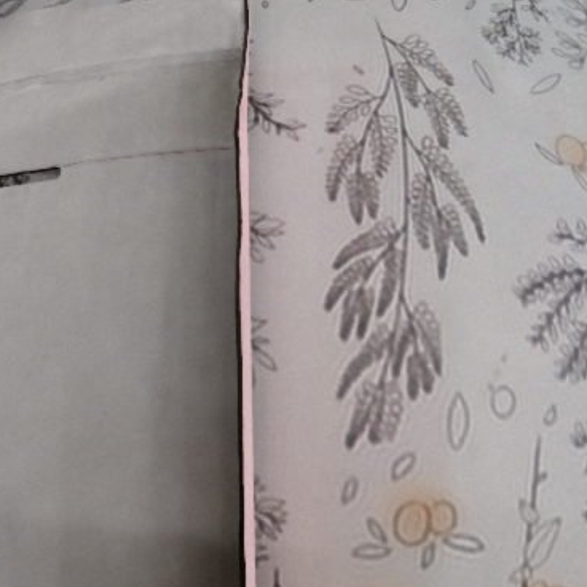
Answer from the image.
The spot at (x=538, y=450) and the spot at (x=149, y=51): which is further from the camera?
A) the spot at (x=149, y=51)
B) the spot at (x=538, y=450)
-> A
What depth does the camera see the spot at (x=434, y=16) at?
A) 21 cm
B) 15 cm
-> B
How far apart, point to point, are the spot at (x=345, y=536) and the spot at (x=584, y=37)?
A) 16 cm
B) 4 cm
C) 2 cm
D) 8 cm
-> A
